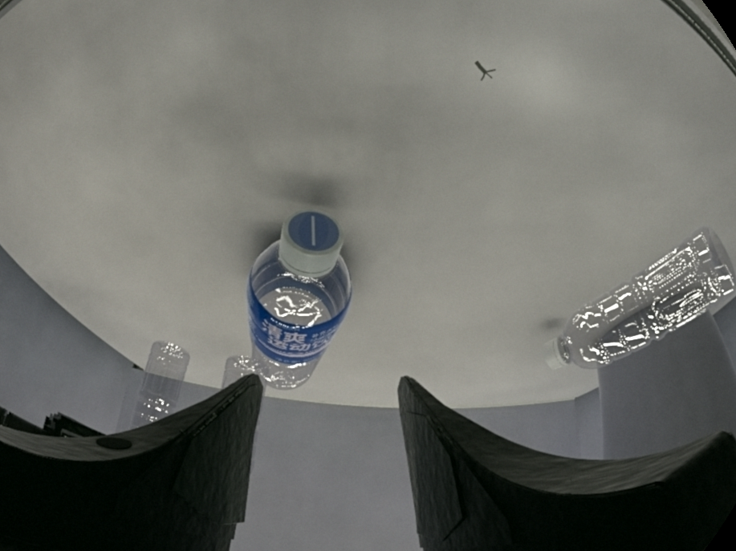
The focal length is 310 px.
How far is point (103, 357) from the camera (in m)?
0.547
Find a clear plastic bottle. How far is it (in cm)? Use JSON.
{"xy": [282, 362], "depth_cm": 21.2}
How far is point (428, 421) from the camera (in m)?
0.076
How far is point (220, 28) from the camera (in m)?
0.094
